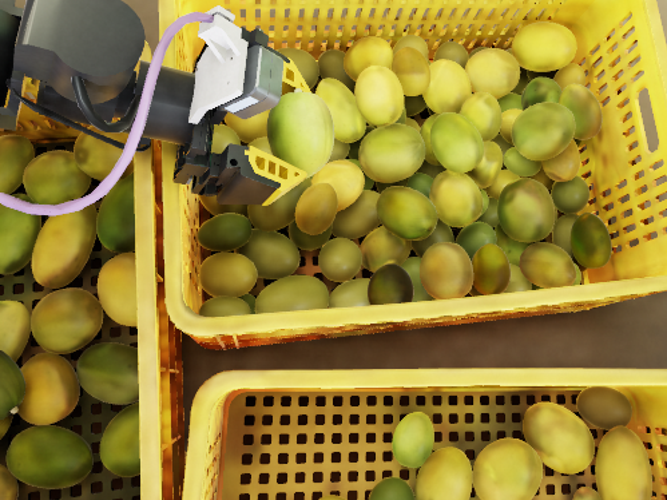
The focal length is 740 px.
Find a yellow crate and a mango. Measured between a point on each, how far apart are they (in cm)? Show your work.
Yellow crate: at (596, 2), depth ≈ 85.3 cm
Mango: at (48, 461), depth ≈ 70.3 cm
Offset across the image ≈ 72.0 cm
Depth offset = 85.3 − 70.3 = 15.0 cm
Total distance = √(offset across the image² + depth offset²) = √(72.0² + 15.0²) = 73.5 cm
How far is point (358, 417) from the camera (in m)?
0.823
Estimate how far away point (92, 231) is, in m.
0.784
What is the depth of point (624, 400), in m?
0.850
